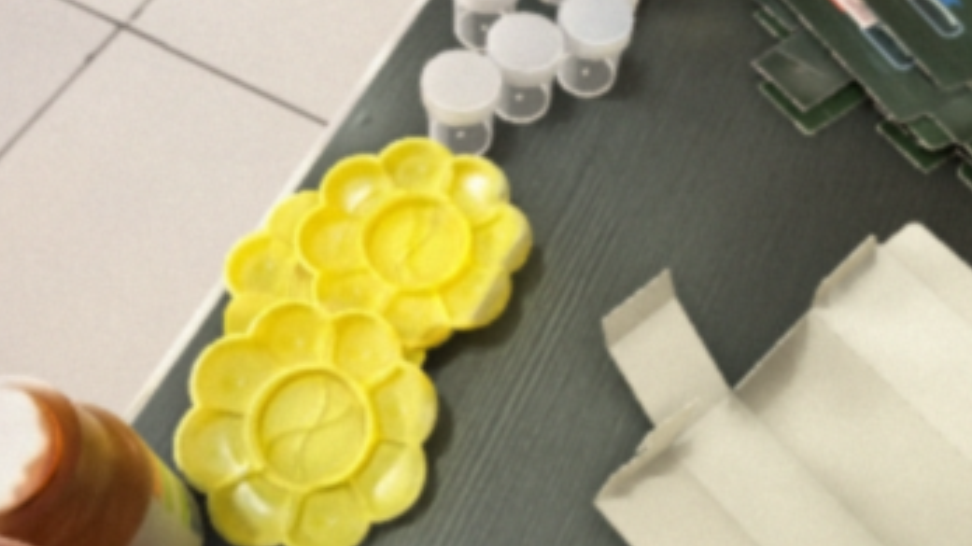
### Verify: width of the yellow flower palette seen at (x=306, y=424) > 14 centimetres?
no

### Tell me the distance from the viewpoint to the yellow flower palette seen at (x=306, y=424). Answer in a sentence.
The depth is 34.0 centimetres.

### Estimate the camera's range to the small brown-white bottle seen at (x=147, y=511). Tell me briefly.
About 27.2 centimetres.

